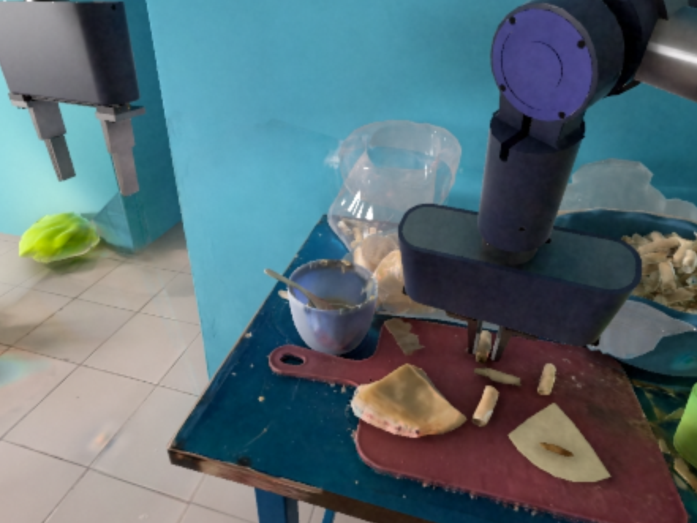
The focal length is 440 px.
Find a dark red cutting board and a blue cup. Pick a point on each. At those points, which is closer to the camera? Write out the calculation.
Dark red cutting board: at (636, 484), depth: about 33.8 cm
Blue cup: at (354, 294), depth: about 50.9 cm
Depths: 33.8 < 50.9
Closer to the camera: dark red cutting board
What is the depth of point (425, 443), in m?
0.370
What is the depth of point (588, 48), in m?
0.180
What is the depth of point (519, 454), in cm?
36.1
